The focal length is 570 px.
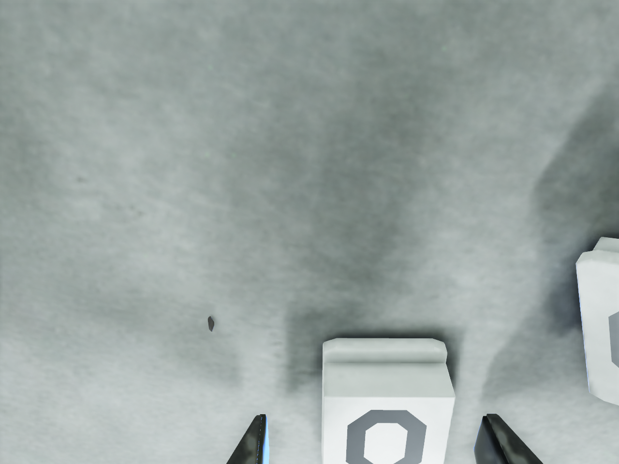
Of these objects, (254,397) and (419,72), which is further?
(254,397)

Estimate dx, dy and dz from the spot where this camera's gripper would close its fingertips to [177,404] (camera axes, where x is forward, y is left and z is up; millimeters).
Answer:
(7, 37, 3)

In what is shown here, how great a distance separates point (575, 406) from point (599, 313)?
0.111 ft

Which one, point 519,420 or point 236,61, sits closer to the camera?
point 236,61

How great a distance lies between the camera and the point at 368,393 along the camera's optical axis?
9.5cm

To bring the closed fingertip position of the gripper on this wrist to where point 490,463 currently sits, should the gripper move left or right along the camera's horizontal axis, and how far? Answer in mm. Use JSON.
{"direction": "right", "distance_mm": 19}

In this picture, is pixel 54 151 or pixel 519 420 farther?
pixel 519 420

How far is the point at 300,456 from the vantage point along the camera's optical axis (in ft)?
0.389

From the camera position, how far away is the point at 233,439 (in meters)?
0.116

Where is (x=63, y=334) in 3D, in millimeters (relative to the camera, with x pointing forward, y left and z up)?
(102, 44, -18)

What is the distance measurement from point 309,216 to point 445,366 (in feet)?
0.121

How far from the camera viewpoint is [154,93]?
0.263 ft

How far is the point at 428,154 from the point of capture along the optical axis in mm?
85

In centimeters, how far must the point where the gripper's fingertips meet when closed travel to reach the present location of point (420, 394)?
1.6

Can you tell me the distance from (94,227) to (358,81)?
48 millimetres

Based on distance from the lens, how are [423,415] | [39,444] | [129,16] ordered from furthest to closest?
1. [39,444]
2. [423,415]
3. [129,16]

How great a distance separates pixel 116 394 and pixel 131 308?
2.2 cm

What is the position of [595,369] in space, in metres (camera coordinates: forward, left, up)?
(0.093, -0.047, -0.023)

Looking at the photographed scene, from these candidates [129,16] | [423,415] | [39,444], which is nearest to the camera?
[129,16]

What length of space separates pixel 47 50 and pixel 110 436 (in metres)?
0.077

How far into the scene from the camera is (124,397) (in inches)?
4.34

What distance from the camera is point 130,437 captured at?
0.380 ft

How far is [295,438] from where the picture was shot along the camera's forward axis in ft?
0.380

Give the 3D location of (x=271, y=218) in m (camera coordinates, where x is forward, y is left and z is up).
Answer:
(0.090, 0.006, 0.002)

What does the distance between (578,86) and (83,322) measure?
89 mm

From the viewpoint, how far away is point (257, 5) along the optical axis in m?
0.074
